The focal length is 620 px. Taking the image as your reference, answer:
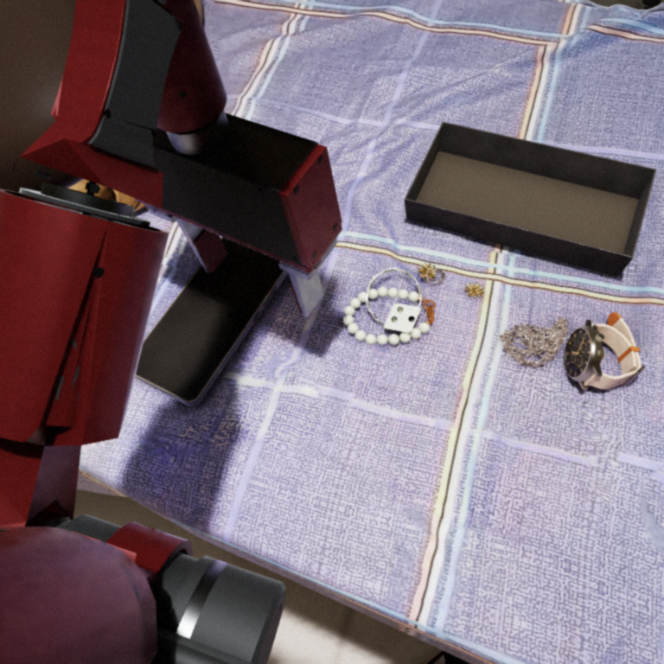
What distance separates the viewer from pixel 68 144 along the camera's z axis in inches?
9.32

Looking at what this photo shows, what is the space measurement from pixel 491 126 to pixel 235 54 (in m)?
0.309

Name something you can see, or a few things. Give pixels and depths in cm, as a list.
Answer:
- beaded bracelet (404, 337): 53.2 cm
- black box (502, 191): 60.5 cm
- wristwatch (587, 366): 47.6 cm

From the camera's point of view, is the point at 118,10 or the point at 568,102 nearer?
the point at 118,10

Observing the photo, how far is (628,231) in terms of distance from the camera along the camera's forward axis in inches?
22.39

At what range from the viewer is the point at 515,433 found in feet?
1.596

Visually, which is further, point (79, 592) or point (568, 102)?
point (568, 102)

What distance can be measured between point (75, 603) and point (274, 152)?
272mm

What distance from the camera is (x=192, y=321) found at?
55.4 centimetres

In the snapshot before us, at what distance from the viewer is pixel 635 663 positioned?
0.403m

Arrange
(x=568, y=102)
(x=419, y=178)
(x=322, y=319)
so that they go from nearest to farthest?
(x=322, y=319) < (x=419, y=178) < (x=568, y=102)

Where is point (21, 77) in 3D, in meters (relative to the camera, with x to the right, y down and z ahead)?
(-0.250, -0.205, 0.502)

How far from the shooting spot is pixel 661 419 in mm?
475

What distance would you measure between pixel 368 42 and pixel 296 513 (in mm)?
535

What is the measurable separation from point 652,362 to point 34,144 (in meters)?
0.471

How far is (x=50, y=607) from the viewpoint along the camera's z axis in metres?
0.147

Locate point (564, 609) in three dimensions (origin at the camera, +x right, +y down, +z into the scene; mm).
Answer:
(156, 186, 419)

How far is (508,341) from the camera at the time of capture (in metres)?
0.525
